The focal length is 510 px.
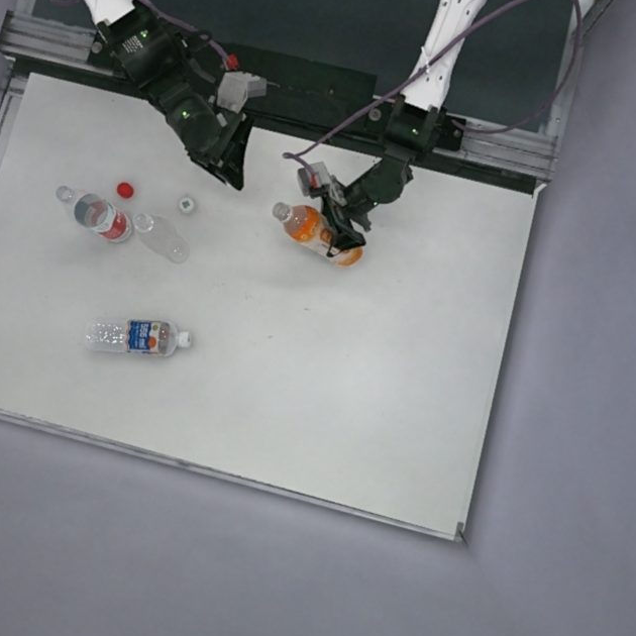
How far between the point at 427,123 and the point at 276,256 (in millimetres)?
422

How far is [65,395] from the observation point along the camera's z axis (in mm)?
1051

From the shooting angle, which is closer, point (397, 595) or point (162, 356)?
point (397, 595)

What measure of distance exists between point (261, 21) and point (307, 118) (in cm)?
23.9

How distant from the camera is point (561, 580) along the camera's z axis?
657 millimetres

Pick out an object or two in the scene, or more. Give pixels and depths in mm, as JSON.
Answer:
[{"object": "orange bottle", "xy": [305, 222], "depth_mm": 858}]

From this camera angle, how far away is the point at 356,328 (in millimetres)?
1049

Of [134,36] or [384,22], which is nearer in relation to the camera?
[134,36]

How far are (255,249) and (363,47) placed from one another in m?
0.49

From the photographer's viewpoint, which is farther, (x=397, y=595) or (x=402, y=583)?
(x=402, y=583)

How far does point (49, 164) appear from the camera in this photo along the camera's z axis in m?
1.09

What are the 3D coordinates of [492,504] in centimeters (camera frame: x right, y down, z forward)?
(32.4, 34.7, 95.5)

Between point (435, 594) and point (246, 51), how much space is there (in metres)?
1.09

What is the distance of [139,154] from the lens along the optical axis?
109.1 centimetres

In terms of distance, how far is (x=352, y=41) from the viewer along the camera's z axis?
109.5cm

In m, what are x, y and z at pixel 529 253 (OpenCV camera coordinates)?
(0.450, -0.136, 1.092)

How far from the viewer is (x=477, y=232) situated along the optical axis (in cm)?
106.0

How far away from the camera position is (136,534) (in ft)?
2.28
